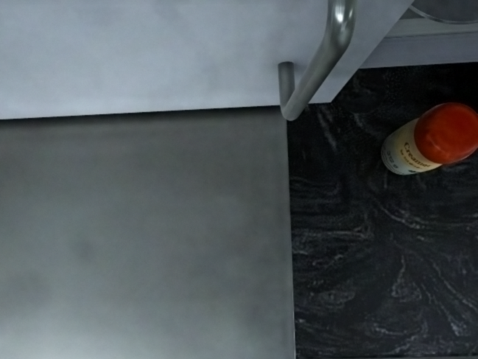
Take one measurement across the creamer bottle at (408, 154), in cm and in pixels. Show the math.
Actual size ≈ 7.1 cm
Edge pixels: (396, 130), (417, 173)
Apparent size = √((417 − 396)² + (173 − 130)²) = 48 px
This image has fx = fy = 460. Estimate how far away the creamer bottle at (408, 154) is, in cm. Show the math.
Distance from the camera = focal length × actual size ÷ apparent size = 460 × 7.1 ÷ 48 = 68.0 cm
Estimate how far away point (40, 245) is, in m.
0.313
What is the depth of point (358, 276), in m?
0.735
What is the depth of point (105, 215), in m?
0.311
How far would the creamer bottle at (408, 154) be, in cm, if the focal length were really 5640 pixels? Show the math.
Distance from the camera = focal length × actual size ÷ apparent size = 5640 × 7.1 ÷ 48 = 834.2 cm
